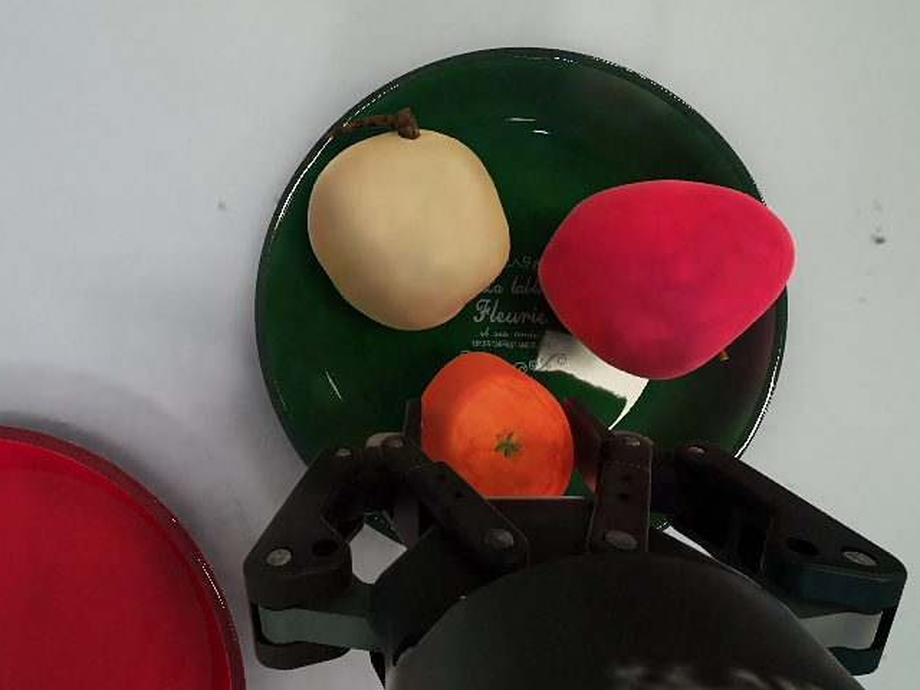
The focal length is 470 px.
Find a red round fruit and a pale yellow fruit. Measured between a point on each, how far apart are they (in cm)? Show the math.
Red round fruit: at (613, 285), depth ≈ 16.3 cm
Pale yellow fruit: at (387, 226), depth ≈ 17.4 cm
Gap across the image ≈ 8.1 cm
Depth gap = 17.4 - 16.3 = 1.1 cm
Straight-line distance = √(gap across the image² + depth gap²) = √(8.1² + 1.1²) = 8.2 cm
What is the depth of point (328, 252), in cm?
18.6
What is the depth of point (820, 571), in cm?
9.8
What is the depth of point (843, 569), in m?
0.10
